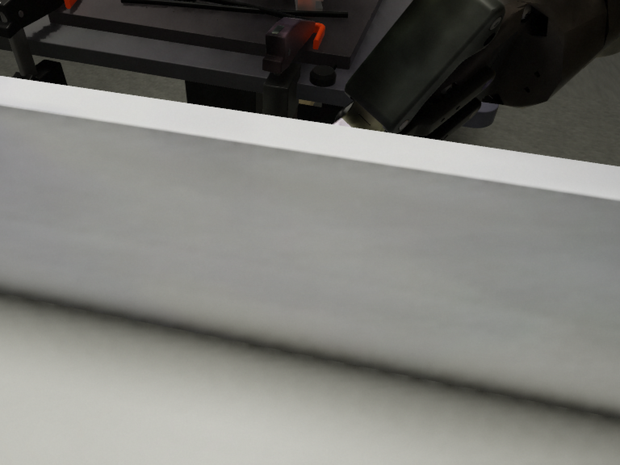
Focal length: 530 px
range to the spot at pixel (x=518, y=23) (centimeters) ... 22.3
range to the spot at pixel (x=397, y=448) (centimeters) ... 20.5
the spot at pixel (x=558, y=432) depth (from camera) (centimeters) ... 21.4
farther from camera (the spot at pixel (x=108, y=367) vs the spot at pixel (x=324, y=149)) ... spot at pixel (x=108, y=367)
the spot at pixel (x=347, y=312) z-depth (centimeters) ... 20.8
